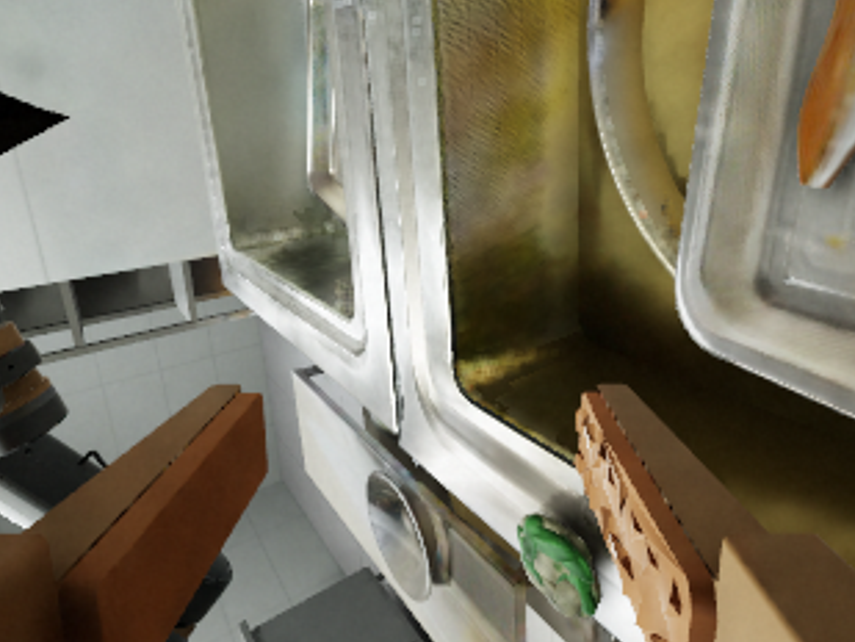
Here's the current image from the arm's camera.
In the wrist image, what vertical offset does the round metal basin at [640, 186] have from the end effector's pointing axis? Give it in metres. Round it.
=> up by 0.02
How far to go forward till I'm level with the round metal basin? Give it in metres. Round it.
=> 0.25
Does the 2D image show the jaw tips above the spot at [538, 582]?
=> yes
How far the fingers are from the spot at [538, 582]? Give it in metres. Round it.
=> 0.25
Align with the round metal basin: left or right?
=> right
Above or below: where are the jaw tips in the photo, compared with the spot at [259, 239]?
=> below
